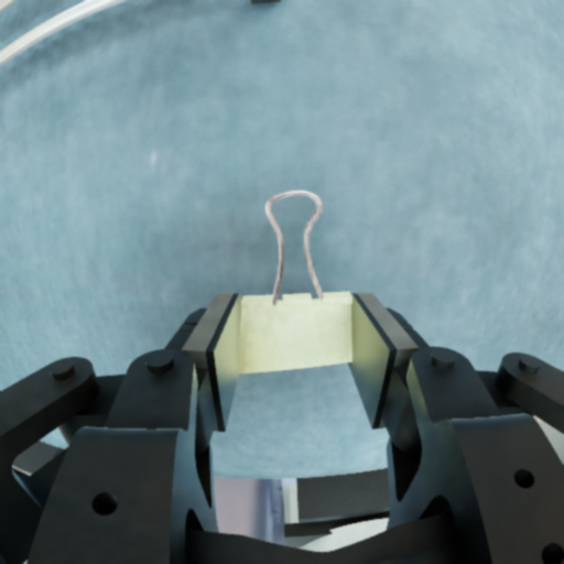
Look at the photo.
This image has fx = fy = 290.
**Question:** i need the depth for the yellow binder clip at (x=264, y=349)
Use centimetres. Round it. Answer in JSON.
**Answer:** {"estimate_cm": 8}

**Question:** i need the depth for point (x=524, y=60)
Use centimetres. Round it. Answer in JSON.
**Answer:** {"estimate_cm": 10}

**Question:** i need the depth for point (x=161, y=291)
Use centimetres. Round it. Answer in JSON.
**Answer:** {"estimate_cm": 15}

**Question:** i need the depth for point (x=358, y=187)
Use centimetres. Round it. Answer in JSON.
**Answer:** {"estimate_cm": 13}

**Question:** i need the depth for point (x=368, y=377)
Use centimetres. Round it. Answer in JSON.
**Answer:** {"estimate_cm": 7}

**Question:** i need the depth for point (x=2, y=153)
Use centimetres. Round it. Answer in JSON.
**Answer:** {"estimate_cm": 12}

